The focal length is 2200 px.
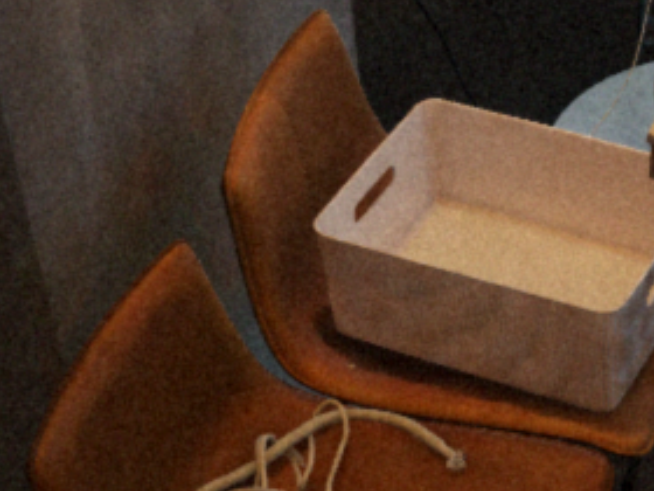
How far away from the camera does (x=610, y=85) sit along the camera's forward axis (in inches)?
157.63

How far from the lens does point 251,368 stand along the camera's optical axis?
2.489 metres

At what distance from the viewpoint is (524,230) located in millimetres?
2712

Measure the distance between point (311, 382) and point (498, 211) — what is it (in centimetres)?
36.3

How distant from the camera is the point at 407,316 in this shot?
2.507 meters

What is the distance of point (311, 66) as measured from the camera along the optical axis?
8.570 feet

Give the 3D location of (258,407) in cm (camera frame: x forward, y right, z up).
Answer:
(249.2, -7.7, -18.2)

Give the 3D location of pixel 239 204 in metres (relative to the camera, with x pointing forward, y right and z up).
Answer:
(2.431, -0.096, 0.045)

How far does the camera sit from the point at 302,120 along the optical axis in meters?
2.588

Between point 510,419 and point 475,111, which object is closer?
point 510,419

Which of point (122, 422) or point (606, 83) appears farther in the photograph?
point (606, 83)

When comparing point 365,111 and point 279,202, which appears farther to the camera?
point 365,111

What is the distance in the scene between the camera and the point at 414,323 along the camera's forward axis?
8.235 feet

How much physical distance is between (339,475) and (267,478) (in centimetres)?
8.0

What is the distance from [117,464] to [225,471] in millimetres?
203

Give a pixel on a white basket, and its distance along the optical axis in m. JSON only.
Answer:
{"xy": [578, 298], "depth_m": 2.610}

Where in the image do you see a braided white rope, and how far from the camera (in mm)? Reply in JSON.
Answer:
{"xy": [440, 447], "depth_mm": 2443}

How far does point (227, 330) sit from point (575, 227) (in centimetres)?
48.9

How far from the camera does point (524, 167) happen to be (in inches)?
105.07
